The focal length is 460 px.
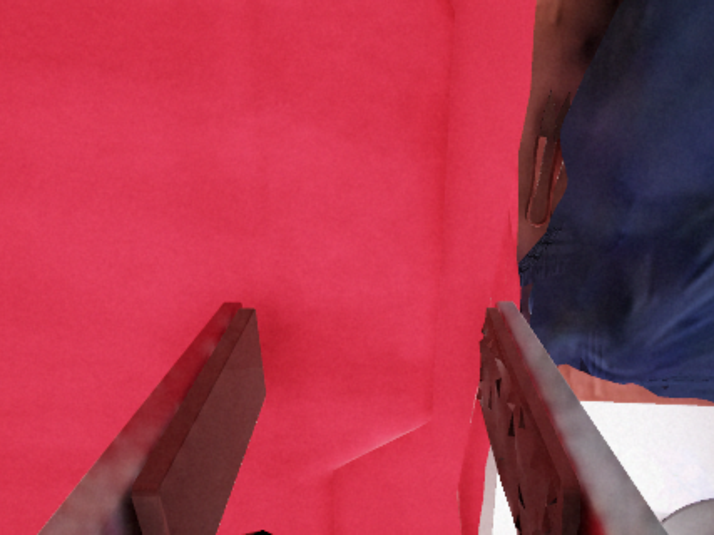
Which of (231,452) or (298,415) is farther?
(298,415)

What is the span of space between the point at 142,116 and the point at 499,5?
0.075 metres

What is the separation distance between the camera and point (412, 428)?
116 millimetres

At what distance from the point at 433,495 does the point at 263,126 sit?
0.103 m

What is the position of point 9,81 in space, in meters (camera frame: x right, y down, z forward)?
(-0.070, -0.038, 0.098)

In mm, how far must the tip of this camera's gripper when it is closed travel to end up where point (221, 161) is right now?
50

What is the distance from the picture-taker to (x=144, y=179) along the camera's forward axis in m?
0.102

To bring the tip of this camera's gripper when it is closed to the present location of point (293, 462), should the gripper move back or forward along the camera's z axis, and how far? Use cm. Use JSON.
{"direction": "forward", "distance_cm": 2.7}

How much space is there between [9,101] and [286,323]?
0.073m

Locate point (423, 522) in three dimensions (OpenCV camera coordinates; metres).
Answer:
(0.019, 0.071, 0.127)

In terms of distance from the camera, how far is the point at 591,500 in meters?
0.048

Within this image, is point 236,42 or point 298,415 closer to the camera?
point 236,42

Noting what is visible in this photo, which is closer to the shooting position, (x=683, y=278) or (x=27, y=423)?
(x=27, y=423)

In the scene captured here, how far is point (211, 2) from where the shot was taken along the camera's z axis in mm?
91

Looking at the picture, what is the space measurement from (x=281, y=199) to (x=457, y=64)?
0.046m

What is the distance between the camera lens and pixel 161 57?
9.3cm

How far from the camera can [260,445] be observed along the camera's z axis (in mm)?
120

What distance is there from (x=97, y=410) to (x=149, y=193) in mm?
60

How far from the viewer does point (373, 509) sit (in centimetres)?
12.8

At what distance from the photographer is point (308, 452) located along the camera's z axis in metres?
0.119

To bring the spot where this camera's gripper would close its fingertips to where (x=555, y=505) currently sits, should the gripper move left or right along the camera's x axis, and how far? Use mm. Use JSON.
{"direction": "right", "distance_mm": 20}

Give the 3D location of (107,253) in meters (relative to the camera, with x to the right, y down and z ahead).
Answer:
(-0.056, -0.003, 0.108)

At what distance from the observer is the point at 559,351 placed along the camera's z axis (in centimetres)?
35.8

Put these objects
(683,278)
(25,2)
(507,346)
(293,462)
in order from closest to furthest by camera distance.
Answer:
(507,346), (25,2), (293,462), (683,278)

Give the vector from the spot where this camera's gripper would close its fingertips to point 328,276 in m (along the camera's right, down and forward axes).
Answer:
(-0.009, -0.015, 0.011)

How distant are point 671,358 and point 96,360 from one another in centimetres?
32.7

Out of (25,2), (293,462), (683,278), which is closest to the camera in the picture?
(25,2)
